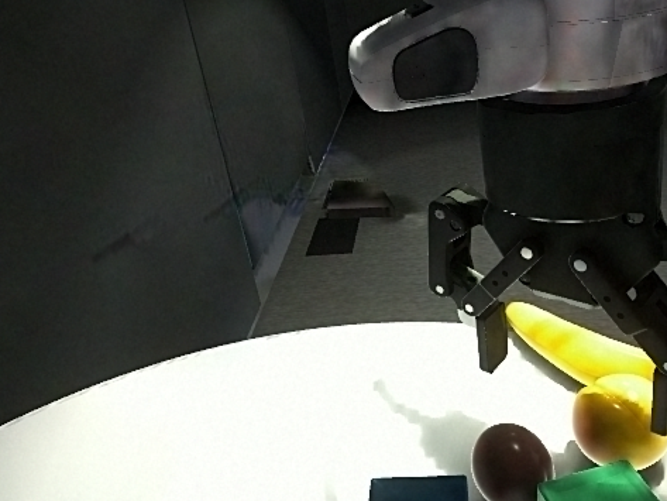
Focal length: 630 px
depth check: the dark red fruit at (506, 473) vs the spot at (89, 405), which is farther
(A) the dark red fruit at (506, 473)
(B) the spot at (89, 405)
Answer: (B)
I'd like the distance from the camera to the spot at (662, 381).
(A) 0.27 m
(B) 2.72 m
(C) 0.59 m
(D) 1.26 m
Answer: (A)
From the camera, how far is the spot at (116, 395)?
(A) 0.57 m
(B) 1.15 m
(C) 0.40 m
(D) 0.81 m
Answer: (A)
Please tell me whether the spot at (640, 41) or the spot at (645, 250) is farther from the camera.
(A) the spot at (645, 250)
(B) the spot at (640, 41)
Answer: (A)
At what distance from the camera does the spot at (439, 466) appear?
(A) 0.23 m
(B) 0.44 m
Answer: (B)
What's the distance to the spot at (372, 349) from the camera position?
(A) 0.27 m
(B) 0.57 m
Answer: (B)
